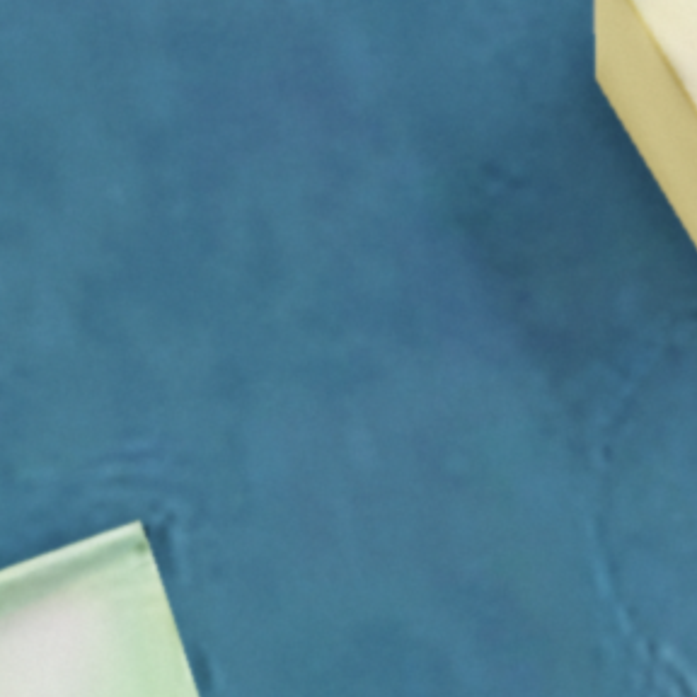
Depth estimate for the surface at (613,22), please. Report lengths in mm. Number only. 650
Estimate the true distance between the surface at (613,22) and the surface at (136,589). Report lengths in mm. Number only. 154
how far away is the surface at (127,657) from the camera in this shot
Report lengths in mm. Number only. 664
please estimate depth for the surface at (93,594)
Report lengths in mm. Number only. 668
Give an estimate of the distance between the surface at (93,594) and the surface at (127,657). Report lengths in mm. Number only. 15
